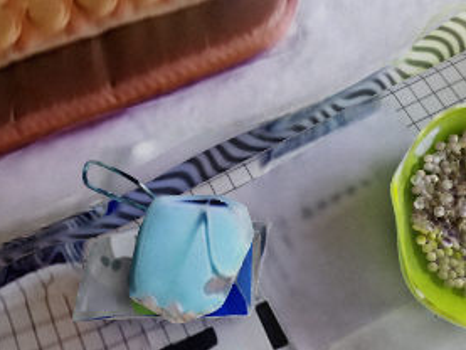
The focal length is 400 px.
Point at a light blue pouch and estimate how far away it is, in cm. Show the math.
Position in the image: (162, 275)
Opposite edges: (139, 304), (170, 195)
Apparent size = √((170 − 139)² + (304 − 195)²) = 113 px
True size ≈ 8.3 cm
Distance from the camera = focal length × true size / apparent size = 400 × 8.3 / 113 = 29.4 cm
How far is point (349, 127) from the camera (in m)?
0.44
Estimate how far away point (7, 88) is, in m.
0.41
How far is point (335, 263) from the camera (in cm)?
39.6
